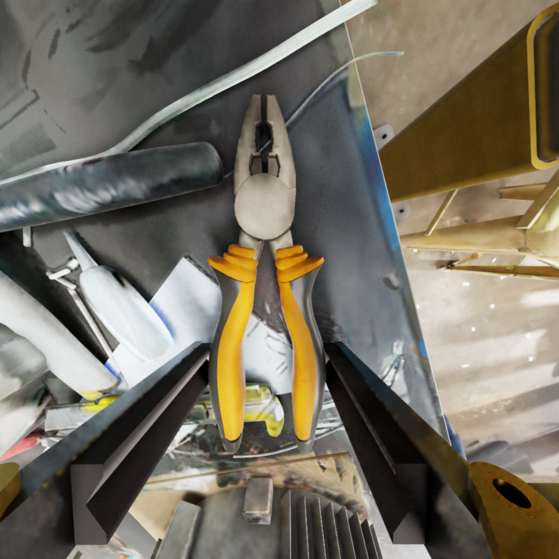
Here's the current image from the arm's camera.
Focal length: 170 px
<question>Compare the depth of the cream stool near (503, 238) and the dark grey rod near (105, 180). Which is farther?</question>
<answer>The cream stool is further away.</answer>
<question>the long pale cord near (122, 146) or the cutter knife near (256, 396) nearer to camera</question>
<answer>The long pale cord sits closer.</answer>
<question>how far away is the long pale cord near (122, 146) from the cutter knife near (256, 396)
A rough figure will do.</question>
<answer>Looks like 6 inches.</answer>
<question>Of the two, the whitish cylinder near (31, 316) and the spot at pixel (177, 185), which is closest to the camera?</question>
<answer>Looks like the spot at pixel (177, 185).</answer>
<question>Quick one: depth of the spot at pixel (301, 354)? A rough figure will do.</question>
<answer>About 4 inches from the camera.</answer>
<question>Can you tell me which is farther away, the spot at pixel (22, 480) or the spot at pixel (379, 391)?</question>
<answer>That would be the spot at pixel (379, 391).</answer>
